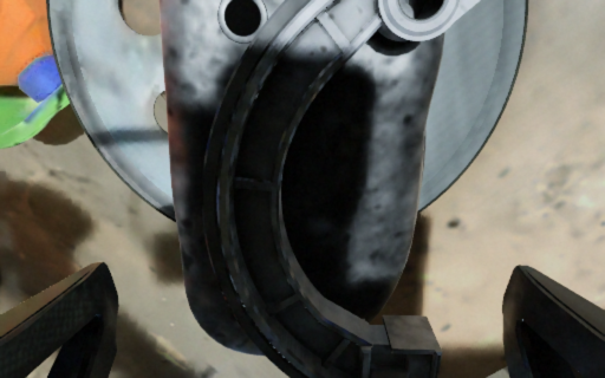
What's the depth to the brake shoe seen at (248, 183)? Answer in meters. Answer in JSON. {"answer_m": 0.112}
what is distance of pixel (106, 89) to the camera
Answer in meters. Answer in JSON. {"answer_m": 0.175}
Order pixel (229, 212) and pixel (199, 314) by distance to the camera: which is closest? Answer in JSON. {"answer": "pixel (229, 212)"}
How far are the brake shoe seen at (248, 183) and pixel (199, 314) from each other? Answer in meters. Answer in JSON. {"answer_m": 0.064}
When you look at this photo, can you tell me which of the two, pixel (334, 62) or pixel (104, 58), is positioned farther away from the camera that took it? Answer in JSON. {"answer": "pixel (104, 58)"}
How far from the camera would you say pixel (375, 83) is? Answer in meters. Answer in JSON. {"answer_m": 0.122}
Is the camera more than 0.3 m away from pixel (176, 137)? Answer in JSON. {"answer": false}
